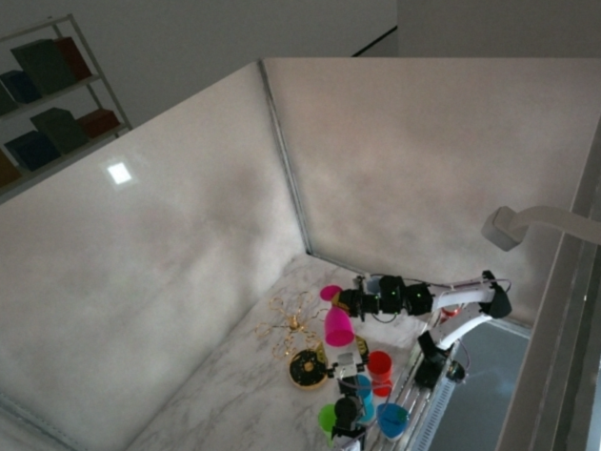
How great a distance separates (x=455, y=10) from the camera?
1.805 meters

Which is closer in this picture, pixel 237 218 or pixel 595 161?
pixel 595 161

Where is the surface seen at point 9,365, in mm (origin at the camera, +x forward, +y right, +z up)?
(935, -746, -359)

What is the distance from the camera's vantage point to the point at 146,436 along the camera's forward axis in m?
1.334

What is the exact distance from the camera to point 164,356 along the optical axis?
134.1 centimetres

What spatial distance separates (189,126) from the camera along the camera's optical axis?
117.6cm

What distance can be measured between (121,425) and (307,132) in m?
1.252

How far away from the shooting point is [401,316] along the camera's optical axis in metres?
1.499

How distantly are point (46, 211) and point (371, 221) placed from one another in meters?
1.123

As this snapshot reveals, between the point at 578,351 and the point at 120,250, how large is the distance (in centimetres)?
110.3

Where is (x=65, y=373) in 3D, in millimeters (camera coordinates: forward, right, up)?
(1059, -682, -428)

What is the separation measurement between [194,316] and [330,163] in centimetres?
79.7

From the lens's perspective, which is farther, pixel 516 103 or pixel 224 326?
pixel 224 326

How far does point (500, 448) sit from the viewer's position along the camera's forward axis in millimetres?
298

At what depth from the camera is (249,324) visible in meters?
1.621

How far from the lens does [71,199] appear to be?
3.127ft

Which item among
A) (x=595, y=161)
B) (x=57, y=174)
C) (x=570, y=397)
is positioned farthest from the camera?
(x=57, y=174)
